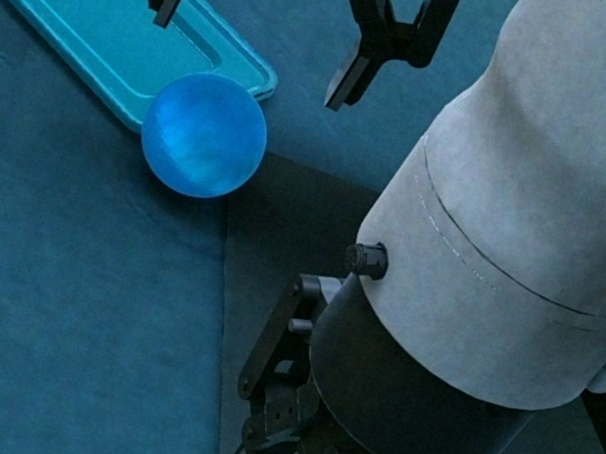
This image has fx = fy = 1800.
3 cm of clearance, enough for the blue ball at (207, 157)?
no
